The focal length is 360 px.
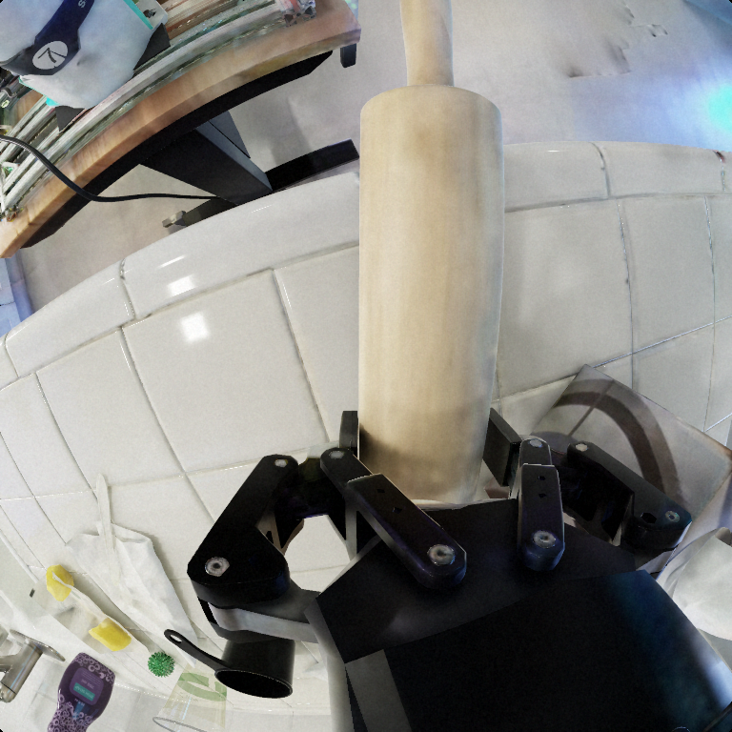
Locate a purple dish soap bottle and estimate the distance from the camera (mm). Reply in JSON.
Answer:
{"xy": [100, 668], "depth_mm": 348}

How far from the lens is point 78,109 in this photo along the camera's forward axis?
0.240 m

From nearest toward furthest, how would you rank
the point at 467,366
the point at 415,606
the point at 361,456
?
the point at 415,606
the point at 467,366
the point at 361,456

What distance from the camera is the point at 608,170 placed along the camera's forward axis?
0.549ft

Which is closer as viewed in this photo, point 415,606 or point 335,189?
point 415,606

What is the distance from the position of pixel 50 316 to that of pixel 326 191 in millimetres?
215

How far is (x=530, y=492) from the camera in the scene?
0.087 m

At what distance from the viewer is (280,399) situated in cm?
20.8

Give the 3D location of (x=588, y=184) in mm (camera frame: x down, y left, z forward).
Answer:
(-114, -139, 172)

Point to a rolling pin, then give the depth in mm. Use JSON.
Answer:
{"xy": [416, 283], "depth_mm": 111}

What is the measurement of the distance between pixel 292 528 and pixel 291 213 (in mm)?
151

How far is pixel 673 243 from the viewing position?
181 mm

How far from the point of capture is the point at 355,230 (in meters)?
0.181

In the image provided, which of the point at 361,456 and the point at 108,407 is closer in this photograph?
the point at 361,456

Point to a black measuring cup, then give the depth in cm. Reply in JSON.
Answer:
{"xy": [262, 663], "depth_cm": 23.0}

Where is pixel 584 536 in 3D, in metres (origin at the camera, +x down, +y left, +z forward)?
(0.046, -0.059, 0.076)

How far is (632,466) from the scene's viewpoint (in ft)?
0.439

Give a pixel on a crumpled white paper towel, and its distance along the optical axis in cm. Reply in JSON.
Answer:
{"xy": [148, 609], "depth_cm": 26.4}

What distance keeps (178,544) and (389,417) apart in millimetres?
242

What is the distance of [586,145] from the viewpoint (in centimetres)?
16.4

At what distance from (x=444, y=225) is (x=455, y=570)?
0.315ft
